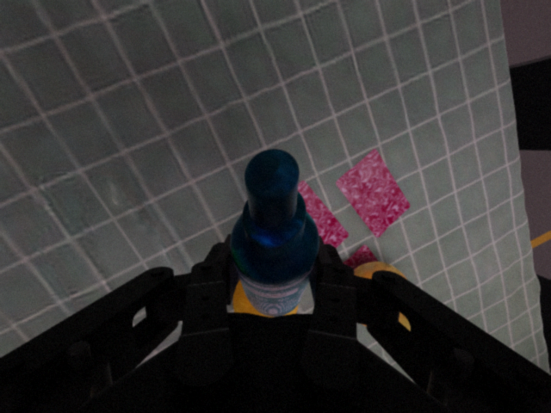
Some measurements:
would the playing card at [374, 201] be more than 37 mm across Yes
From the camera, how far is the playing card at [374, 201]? 308 mm
